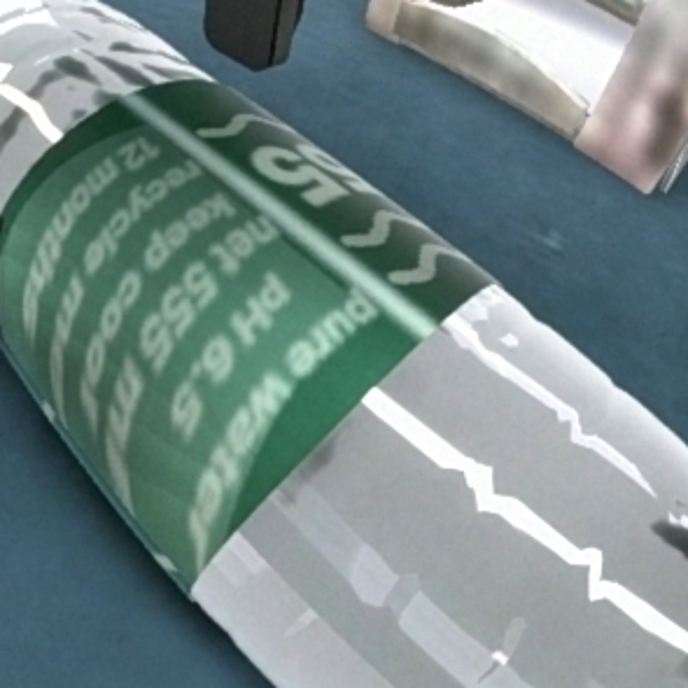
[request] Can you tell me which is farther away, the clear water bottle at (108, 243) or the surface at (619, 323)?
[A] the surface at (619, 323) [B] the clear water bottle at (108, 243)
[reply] [A]
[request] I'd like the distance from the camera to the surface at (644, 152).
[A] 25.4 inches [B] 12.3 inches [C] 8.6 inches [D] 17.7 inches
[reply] [C]
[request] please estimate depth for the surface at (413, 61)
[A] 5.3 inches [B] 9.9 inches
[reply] [B]
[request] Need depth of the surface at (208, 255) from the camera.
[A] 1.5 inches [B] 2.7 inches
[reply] [B]
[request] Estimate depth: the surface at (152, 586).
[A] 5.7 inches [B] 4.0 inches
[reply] [B]
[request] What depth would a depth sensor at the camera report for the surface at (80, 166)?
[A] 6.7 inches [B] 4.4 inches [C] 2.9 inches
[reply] [C]
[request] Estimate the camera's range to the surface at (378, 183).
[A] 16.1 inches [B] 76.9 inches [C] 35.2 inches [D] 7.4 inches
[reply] [D]
